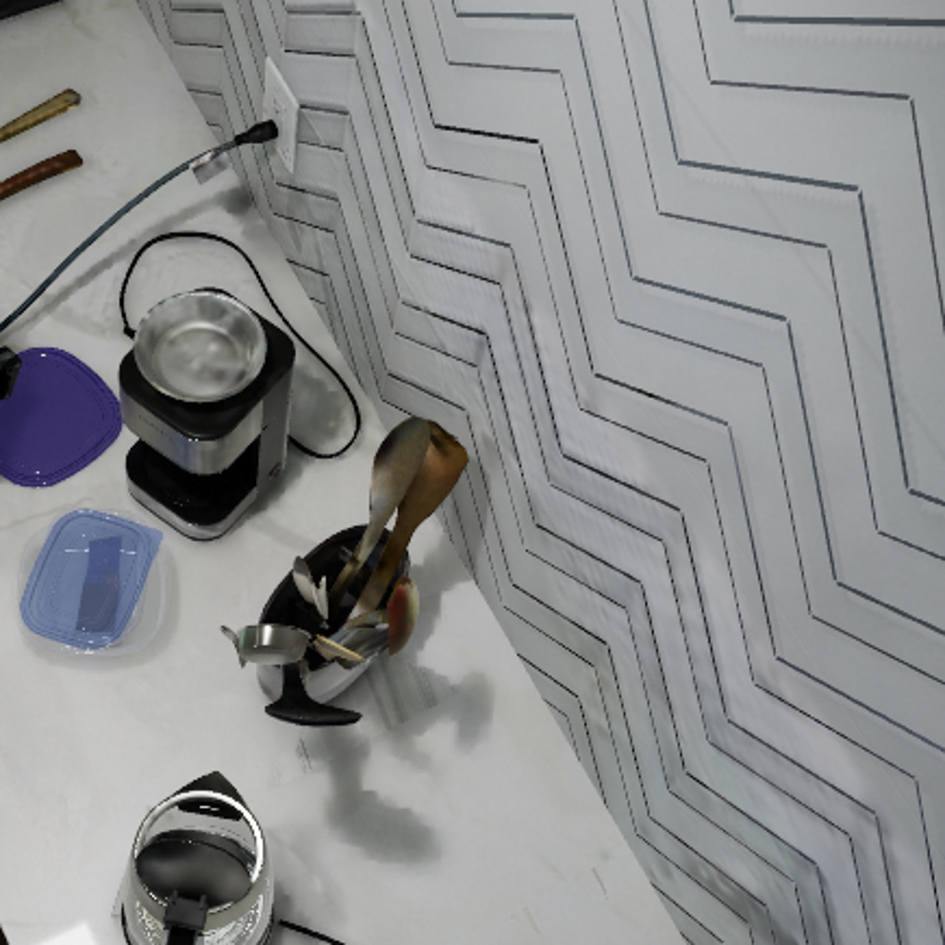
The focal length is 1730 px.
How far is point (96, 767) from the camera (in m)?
1.87
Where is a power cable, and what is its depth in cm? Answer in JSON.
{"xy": [205, 172], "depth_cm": 200.0}
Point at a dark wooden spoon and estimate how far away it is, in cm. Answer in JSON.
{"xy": [61, 161], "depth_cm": 221.0}
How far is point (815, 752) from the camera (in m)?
1.43
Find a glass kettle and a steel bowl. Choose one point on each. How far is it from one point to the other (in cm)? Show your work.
Glass kettle: pixel (222, 920), depth ≈ 160.2 cm
Steel bowl: pixel (211, 355), depth ≈ 183.0 cm
Difference across the image ≈ 54.6 cm
Depth difference = 183.0 − 160.2 = 22.8 cm
Distance = √(difference across the image² + depth difference²) = √(54.6² + 22.8²) = 59.2 cm
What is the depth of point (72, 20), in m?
2.33
